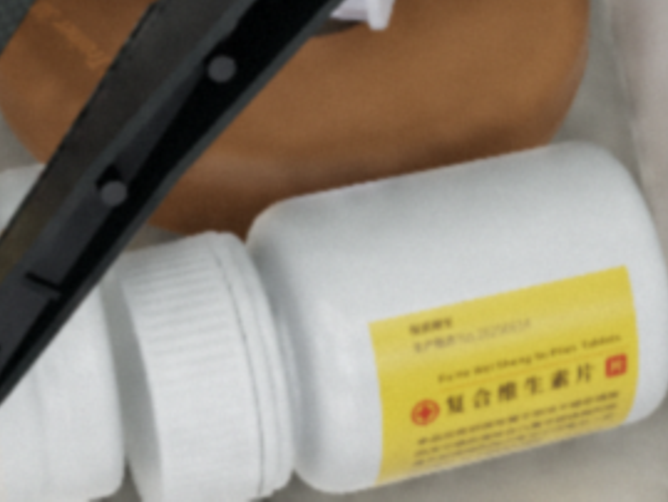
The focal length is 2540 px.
> Find the true width of the white bottle at pixel column 420, row 269. Roughly is fine. Write numbers in words.
five centimetres
